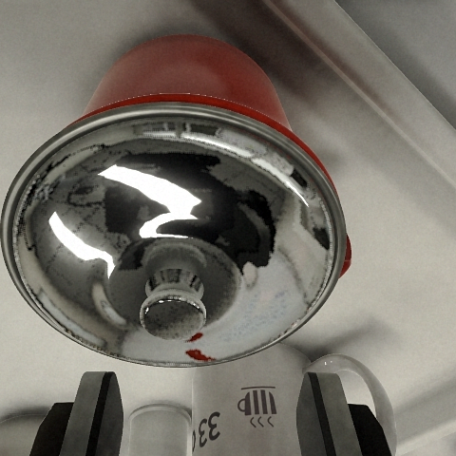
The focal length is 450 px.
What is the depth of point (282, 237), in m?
0.112
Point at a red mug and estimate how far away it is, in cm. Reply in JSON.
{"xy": [204, 65], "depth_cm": 13.6}
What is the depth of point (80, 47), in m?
0.169
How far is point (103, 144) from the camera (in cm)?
10.0
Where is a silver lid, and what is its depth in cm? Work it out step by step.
Position in the image: (211, 270)
Edges: (0, 234), (346, 234)
Apparent size = 346 − 0 = 346 px
Real size ≈ 9.2 cm
Distance from the camera = focal length × real size / apparent size = 450 × 9.2 / 346 = 12.0 cm
